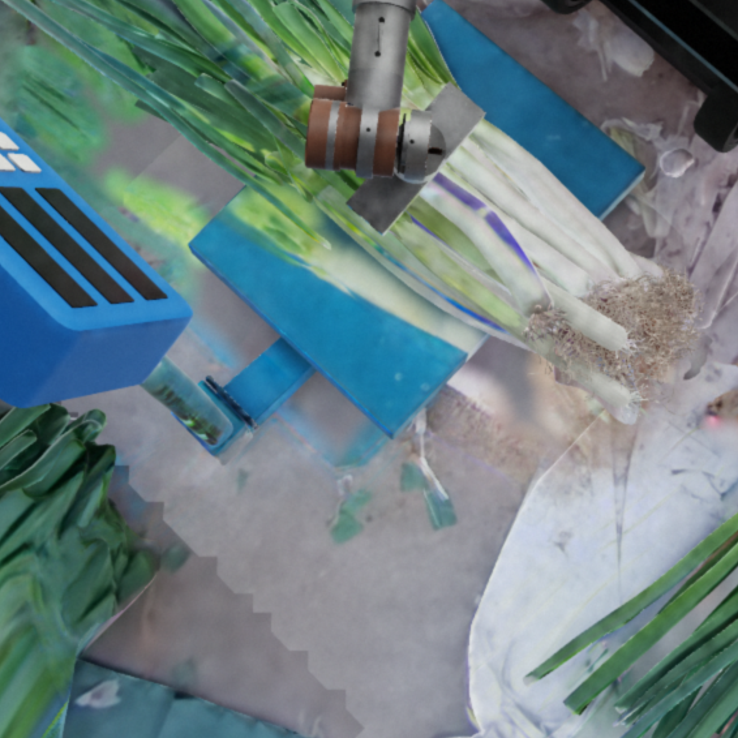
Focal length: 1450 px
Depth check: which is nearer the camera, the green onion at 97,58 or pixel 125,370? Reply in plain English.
The nearer one is pixel 125,370.
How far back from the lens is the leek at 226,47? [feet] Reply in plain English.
Roughly 5.0 feet.
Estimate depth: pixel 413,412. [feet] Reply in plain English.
Around 5.2 feet.
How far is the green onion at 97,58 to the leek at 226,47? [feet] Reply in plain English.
Close to 0.6 feet.
